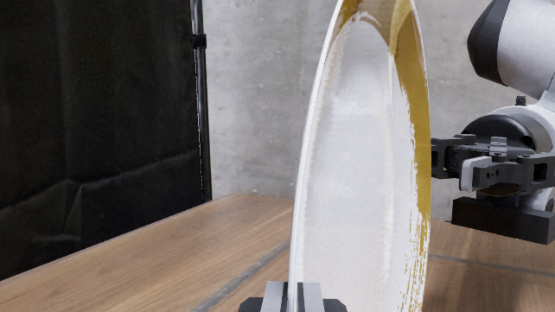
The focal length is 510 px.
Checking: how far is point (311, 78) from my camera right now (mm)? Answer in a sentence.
The depth is 1076 millimeters.
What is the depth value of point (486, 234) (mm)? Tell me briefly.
Roughly 912 millimeters.
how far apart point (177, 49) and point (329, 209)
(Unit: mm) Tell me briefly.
approx 856 millimeters
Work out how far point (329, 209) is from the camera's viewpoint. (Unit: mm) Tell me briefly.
215 millimeters, roughly.
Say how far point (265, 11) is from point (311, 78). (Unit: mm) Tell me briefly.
Around 181 millimeters.
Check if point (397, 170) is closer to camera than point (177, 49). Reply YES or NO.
YES
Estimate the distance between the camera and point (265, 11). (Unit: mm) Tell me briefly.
Roughly 1103 millimeters.
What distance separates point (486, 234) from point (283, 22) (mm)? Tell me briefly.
Around 588 millimeters.
